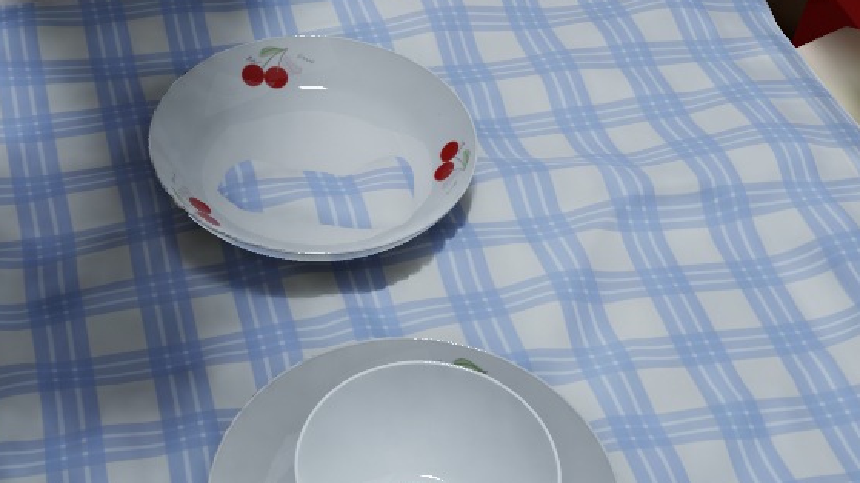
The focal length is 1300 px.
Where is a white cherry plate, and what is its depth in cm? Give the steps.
Location: (233, 93)
Opposite edges: (149, 148), (478, 148)
Size in pixels = 478 - 149 = 329 px
Actual size ~ 19.0 cm
Distance = focal length * actual size / size in pixels = 1300 * 19.0 / 329 = 75.1 cm
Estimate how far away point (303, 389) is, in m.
0.64
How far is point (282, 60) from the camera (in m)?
0.82
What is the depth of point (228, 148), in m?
0.78
